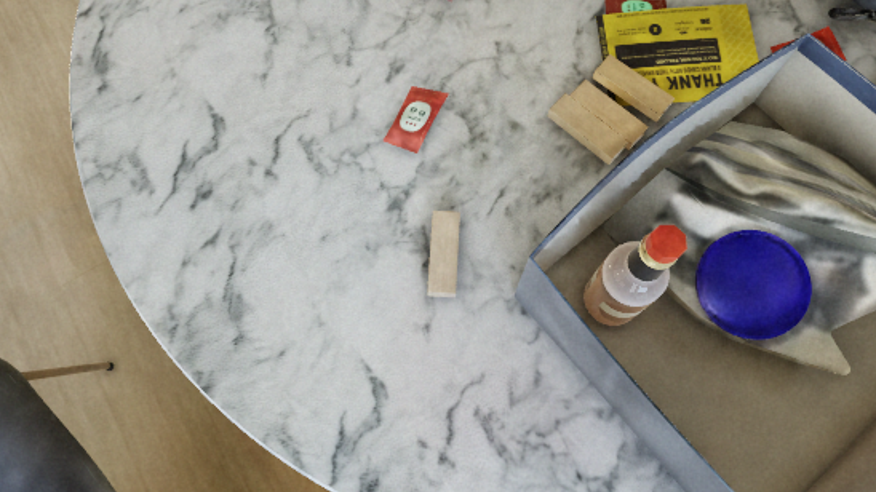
Input: How wide is the blue lid near <752, 294>, for grasping purposes?
Output: 0.087 meters.
